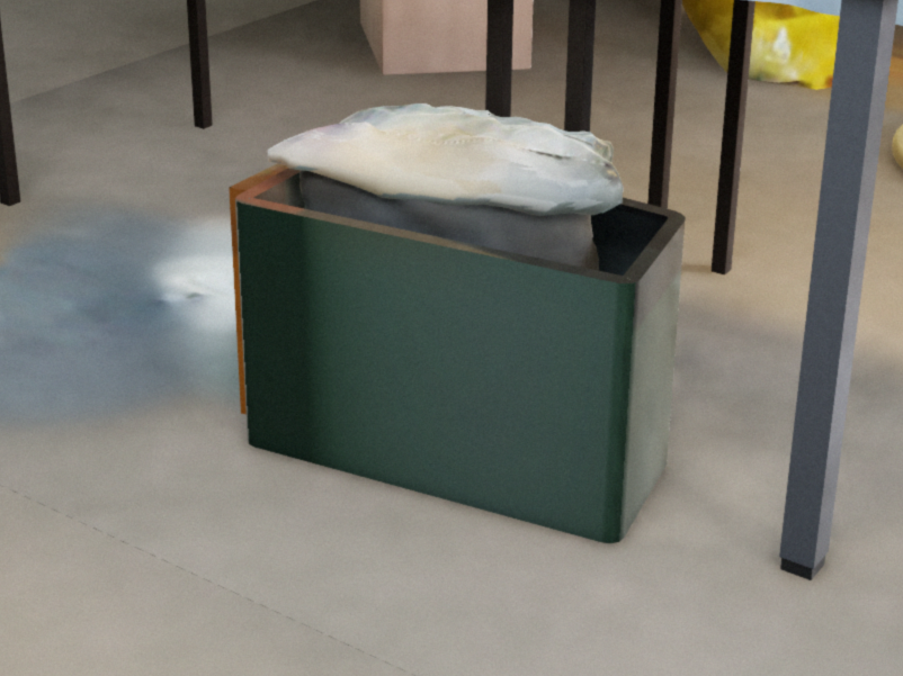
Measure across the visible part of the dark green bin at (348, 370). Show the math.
Physical size ≈ 52.6 cm
Edge pixels: (242, 337), (673, 375)
Apparent size = √((673 - 242)² + (375 - 337)²) = 433 px
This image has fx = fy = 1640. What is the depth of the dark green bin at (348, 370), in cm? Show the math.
Depth = focal length · physical size / apparent size = 1640 · 52.6 / 433 = 199.2 cm
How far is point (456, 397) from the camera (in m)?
1.904
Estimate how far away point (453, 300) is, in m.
1.853
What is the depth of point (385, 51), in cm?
340.4
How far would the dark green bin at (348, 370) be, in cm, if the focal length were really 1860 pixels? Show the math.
Depth = focal length · physical size / apparent size = 1860 · 52.6 / 433 = 225.9 cm
